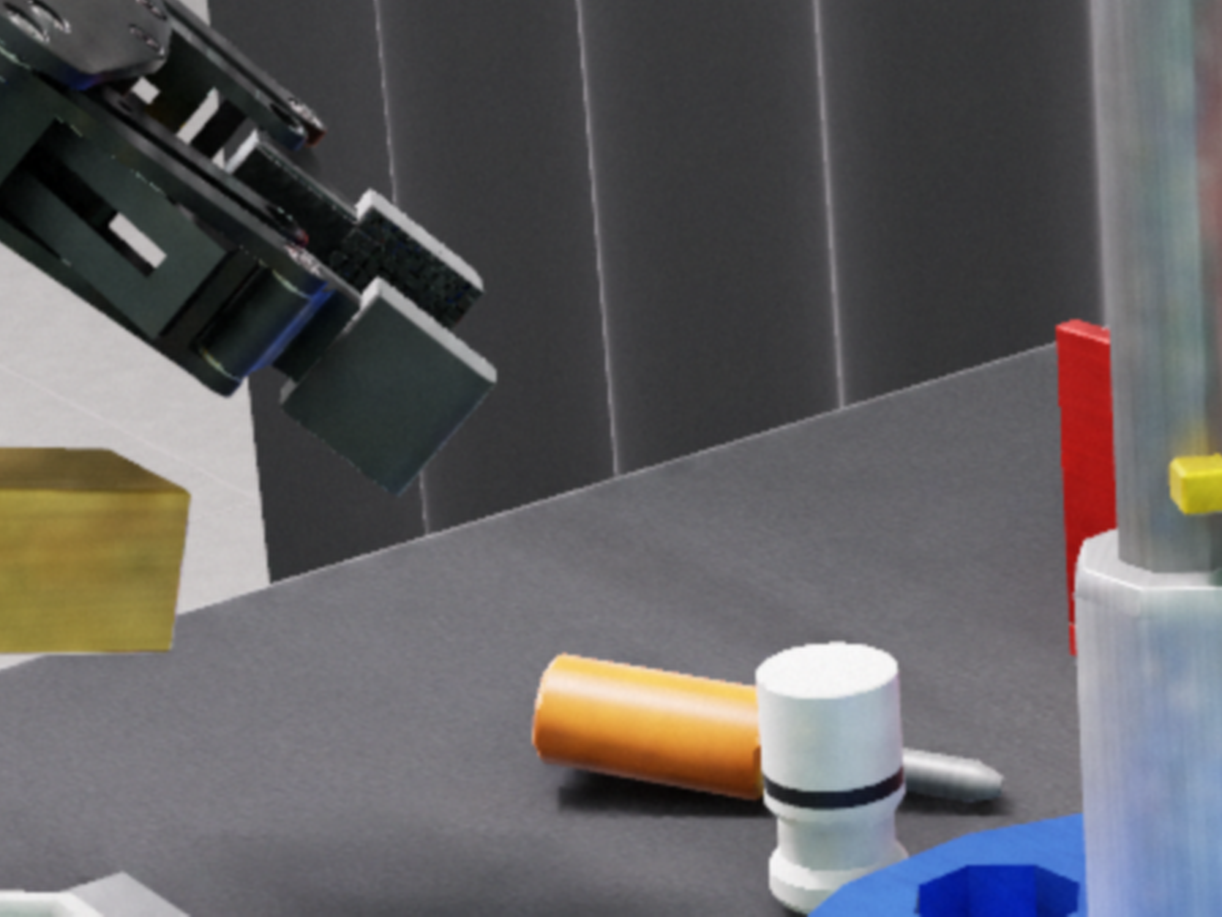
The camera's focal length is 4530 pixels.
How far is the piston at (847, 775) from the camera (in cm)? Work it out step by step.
Real size: about 1.8 cm
Endpoints: (764, 782), (902, 772)
Apparent size = sqrt((902 - 764)^2 + (782 - 772)^2) = 138 px
Distance = focal length * real size / apparent size = 4530 * 1.8 / 138 = 59.1 cm
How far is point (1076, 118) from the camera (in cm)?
190.8
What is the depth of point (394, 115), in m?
2.317
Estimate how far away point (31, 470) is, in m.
0.528
